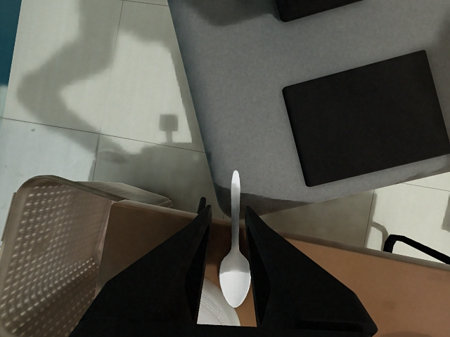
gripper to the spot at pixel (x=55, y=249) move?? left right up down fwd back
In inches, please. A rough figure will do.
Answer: left: 13 in / down: 7 in / forward: 3 in
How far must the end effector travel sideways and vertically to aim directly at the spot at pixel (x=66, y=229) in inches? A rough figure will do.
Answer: left: 13 in / down: 6 in
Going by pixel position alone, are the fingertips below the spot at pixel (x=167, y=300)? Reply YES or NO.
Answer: NO
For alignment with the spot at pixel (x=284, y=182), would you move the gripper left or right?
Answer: right
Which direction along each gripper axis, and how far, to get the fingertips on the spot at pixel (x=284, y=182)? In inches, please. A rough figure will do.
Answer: right: 3 in / down: 1 in / forward: 3 in
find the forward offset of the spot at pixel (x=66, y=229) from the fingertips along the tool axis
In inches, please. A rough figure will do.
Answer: 4 in
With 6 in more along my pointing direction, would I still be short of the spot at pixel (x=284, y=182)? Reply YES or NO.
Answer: NO
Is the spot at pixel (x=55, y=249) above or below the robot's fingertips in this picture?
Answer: below
